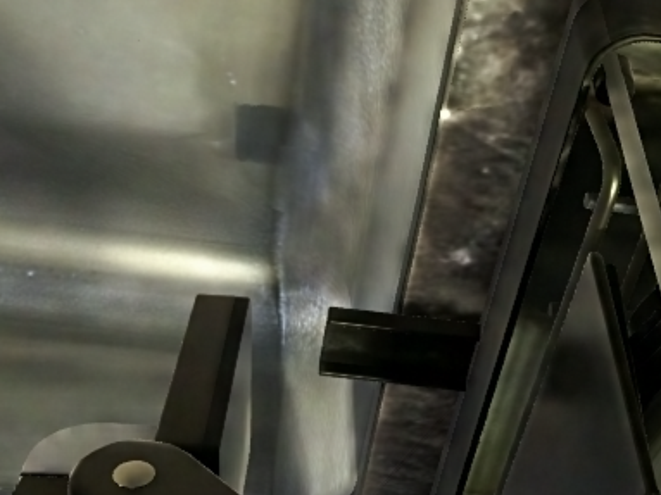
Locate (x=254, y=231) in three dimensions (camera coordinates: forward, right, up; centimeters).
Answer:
(63.6, -3.7, 0.8)

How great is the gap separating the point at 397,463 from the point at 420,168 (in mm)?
140

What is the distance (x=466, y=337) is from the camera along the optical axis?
17.91 inches

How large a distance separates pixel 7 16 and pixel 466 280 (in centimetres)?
24.3

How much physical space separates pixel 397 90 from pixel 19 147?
0.649 ft

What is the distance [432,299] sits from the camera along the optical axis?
1.508 ft

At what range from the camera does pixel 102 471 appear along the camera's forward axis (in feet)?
0.37

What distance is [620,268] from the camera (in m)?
0.43

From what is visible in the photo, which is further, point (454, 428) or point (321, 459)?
point (321, 459)

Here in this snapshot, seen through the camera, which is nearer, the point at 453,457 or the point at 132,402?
the point at 453,457

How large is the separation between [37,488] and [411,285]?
0.34 m

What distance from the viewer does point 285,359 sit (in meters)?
0.63

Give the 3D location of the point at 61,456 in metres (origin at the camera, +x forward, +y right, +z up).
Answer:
(0.126, -0.026, -0.020)

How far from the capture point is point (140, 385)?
24.13 inches

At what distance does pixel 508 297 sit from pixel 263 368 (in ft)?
0.79

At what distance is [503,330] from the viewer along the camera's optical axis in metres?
0.41

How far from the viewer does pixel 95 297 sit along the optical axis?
64.4cm

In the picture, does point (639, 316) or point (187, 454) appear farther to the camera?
point (639, 316)

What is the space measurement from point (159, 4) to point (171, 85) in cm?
4.2

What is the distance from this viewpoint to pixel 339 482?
0.57 meters

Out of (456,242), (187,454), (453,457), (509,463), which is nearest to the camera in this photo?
(187,454)

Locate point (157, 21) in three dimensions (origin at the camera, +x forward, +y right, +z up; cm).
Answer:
(55.9, -7.4, 9.7)

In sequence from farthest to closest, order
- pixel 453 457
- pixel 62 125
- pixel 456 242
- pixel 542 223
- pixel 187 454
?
1. pixel 62 125
2. pixel 453 457
3. pixel 456 242
4. pixel 542 223
5. pixel 187 454
